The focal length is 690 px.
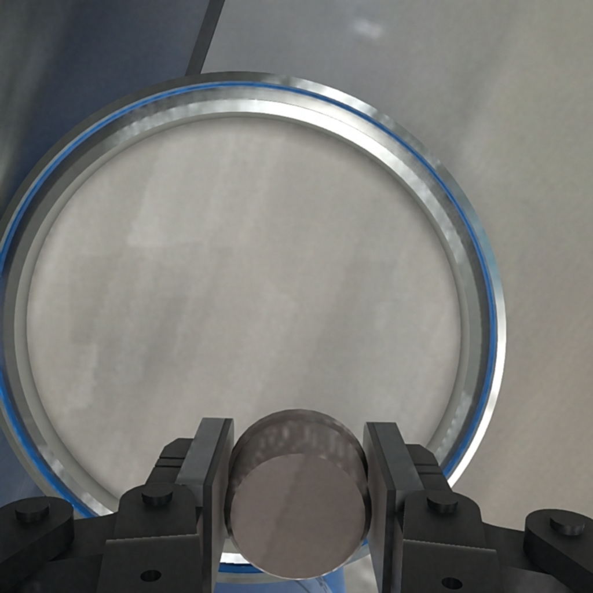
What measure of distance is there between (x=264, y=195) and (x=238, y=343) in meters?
0.048

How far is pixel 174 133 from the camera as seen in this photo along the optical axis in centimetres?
20.8

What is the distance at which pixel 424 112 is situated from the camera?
1.313 ft

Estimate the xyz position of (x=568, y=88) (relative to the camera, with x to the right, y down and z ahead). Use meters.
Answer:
(0.156, -0.119, 0.397)

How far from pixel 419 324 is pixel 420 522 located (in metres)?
0.116

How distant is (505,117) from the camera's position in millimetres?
400

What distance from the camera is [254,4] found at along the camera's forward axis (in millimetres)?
390

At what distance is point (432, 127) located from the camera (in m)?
0.402

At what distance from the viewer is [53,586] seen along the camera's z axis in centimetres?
10.3

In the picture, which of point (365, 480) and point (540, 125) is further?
point (540, 125)

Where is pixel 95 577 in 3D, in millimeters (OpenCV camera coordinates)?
(-31, 43, 105)

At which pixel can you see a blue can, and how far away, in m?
(449, 442), 0.219 m

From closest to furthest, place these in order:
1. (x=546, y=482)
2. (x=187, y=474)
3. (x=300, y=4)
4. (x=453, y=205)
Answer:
(x=187, y=474) → (x=453, y=205) → (x=300, y=4) → (x=546, y=482)

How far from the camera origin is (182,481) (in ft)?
0.396

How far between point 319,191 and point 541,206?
0.243m

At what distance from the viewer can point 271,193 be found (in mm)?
211

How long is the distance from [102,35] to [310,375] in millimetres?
138
